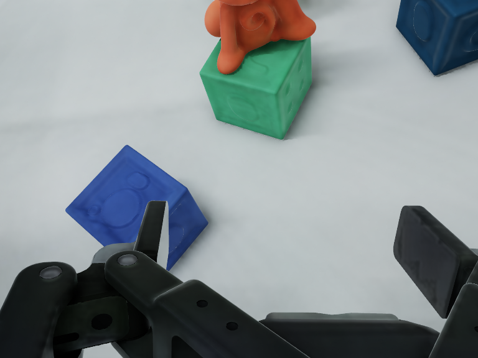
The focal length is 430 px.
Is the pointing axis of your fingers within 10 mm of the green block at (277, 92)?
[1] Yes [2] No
[2] No
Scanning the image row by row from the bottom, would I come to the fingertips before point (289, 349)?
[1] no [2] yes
[1] no
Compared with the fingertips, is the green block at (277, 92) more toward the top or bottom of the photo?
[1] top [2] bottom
[1] top
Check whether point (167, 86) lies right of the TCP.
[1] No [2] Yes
[1] No
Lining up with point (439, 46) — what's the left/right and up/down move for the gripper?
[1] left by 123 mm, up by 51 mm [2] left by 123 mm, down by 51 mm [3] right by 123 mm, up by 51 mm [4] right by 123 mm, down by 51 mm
[3] right by 123 mm, up by 51 mm
